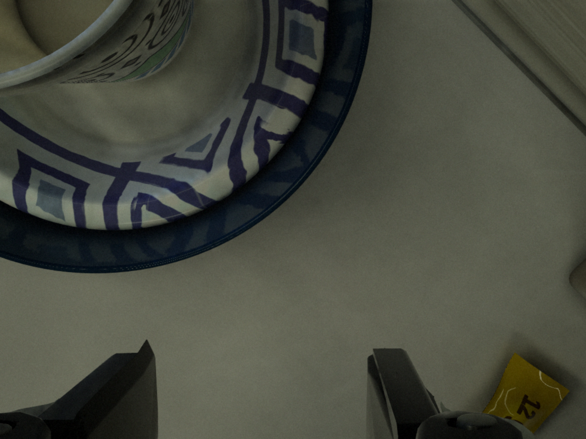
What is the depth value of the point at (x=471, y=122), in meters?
Around 0.276 meters
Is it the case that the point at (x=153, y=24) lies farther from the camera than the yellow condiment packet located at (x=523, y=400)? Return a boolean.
False
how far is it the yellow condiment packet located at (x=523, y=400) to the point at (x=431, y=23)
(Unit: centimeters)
Around 16.1 centimeters
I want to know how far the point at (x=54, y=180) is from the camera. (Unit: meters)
Around 0.236 meters
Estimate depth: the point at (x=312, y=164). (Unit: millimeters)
Around 213 millimeters
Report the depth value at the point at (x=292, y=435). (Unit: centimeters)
Around 29.4 centimeters
